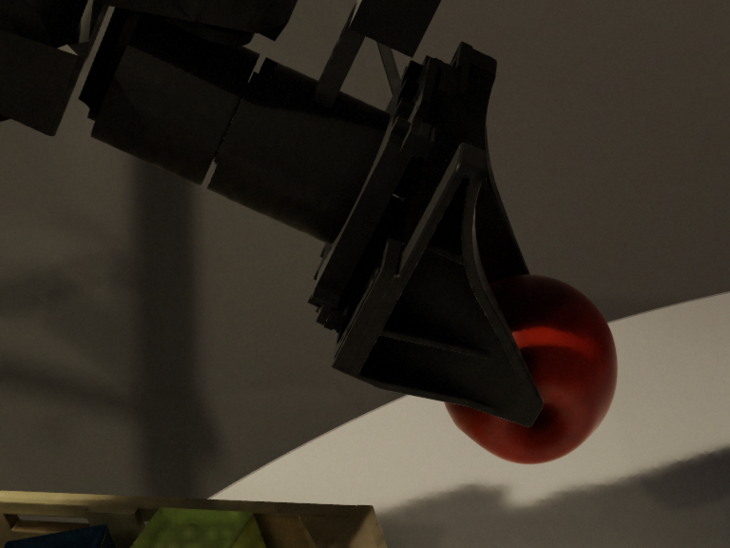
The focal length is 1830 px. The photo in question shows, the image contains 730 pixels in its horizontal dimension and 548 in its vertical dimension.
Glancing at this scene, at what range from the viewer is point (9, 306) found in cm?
193.6

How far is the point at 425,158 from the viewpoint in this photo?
67.6 centimetres

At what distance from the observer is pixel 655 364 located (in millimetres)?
983

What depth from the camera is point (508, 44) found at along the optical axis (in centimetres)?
162.0

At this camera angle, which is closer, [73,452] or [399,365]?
[399,365]

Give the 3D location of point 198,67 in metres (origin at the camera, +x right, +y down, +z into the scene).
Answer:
(-0.063, -0.078, 0.690)

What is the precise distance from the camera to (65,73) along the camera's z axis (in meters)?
0.670

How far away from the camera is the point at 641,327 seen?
101.9 cm

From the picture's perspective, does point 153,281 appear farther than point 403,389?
Yes

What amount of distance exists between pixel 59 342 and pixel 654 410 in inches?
43.51

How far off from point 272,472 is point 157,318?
35.98 inches

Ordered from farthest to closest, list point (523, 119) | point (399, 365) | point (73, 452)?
point (73, 452) > point (523, 119) > point (399, 365)

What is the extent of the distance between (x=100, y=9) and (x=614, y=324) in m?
0.444

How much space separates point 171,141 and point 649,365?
38.1 centimetres

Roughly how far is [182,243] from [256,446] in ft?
0.835

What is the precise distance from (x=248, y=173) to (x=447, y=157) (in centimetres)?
9.9

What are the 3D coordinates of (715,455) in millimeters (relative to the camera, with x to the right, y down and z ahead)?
(172, 89, 899)

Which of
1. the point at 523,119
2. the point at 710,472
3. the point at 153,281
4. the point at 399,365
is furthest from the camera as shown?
the point at 153,281

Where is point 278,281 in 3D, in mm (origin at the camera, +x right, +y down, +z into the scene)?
(-86, 7, 1825)

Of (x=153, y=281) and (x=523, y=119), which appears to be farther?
(x=153, y=281)

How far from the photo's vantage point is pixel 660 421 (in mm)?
936

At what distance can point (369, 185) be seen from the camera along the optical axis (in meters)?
0.684

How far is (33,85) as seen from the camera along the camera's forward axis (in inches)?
26.49
